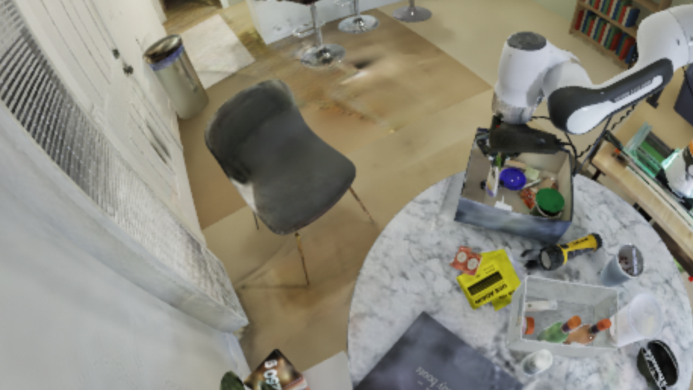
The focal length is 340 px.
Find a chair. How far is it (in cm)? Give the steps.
Position in the image: (288, 179)
Edges: (242, 197), (328, 144)
Apparent span = sqrt((328 - 242)^2 + (197 - 144)^2) = 101 px
True span: about 44.4 cm
Distance from the camera = focal length * true span / apparent span = 340 * 44.4 / 101 = 149.5 cm
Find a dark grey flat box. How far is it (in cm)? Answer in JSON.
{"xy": [424, 365], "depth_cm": 70.4}
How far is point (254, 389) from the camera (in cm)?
58.8
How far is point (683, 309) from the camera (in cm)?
69.7
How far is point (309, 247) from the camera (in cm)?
174.6
